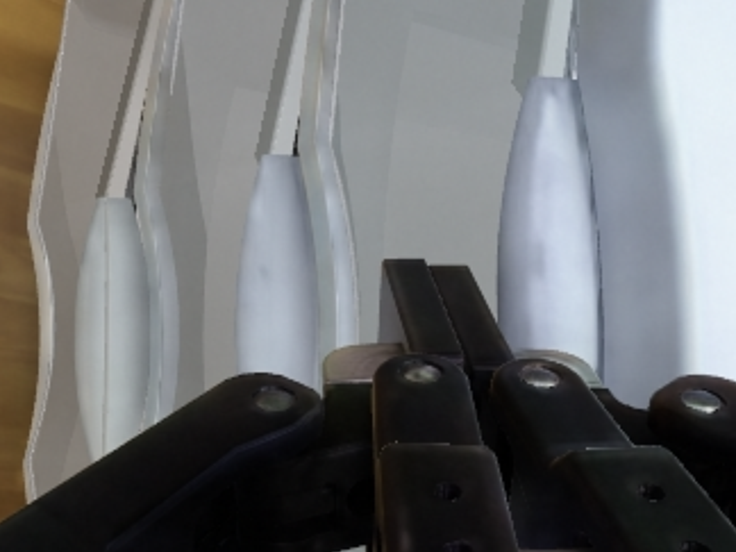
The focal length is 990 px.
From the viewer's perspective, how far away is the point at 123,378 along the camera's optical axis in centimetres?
29.1

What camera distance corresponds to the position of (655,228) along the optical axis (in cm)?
17.5

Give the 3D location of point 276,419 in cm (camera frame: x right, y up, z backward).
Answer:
(-1.1, -1.7, -11.5)

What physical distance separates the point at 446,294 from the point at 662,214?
0.043 meters

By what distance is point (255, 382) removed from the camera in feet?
0.399

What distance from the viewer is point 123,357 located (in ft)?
0.955

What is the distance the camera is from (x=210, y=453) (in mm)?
107

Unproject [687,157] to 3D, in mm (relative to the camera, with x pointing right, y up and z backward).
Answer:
(54, 20, -174)

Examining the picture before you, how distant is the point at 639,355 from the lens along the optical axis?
0.574 ft

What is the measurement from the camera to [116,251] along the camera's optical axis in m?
0.293

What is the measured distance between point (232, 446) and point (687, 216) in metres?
0.099

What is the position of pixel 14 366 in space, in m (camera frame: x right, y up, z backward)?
(-0.147, -0.038, -0.402)

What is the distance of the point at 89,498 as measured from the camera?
99 millimetres

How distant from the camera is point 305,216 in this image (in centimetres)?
24.0
